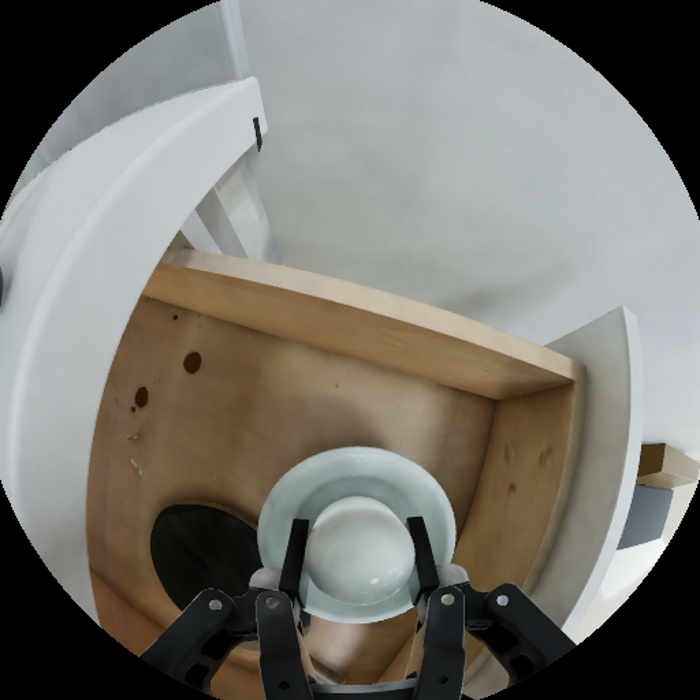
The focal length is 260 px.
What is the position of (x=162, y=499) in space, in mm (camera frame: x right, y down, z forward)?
(-168, 134, 159)

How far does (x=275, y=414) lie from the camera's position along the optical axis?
7.30 inches

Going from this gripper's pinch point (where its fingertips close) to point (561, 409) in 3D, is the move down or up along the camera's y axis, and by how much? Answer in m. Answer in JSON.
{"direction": "up", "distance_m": 0.048}

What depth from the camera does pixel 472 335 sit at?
0.359 ft

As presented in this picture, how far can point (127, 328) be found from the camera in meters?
0.203

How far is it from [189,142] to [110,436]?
0.892 ft

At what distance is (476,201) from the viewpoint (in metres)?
0.116

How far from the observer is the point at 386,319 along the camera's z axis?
0.115 m

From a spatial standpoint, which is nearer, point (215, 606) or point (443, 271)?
point (215, 606)

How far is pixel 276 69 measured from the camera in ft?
0.211

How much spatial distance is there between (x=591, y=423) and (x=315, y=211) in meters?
0.221

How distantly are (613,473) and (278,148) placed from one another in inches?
9.76

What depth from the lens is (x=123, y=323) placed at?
6.7cm

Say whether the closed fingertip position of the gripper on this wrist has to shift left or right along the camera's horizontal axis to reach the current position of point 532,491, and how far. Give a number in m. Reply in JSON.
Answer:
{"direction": "right", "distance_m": 0.104}

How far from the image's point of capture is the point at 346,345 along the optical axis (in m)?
0.171

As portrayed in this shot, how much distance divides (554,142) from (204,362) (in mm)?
275

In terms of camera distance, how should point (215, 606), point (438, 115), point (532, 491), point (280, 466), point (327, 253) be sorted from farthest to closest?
1. point (327, 253)
2. point (280, 466)
3. point (532, 491)
4. point (438, 115)
5. point (215, 606)

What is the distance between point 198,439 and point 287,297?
0.481 feet

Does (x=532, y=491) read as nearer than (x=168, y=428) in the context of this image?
Yes

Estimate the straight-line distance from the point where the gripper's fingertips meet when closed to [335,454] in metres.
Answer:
0.039

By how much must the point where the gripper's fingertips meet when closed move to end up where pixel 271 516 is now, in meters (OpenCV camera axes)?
(-0.042, -0.001, 0.006)

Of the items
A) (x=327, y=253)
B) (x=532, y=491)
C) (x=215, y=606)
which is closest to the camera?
(x=215, y=606)

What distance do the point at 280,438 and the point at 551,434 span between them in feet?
0.602

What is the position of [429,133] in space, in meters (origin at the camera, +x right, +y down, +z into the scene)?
(0.038, -0.103, 0.087)

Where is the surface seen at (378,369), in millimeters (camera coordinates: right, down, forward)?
(22, 15, 197)

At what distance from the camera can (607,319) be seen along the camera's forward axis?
0.306ft

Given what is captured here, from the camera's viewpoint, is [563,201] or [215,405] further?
[215,405]
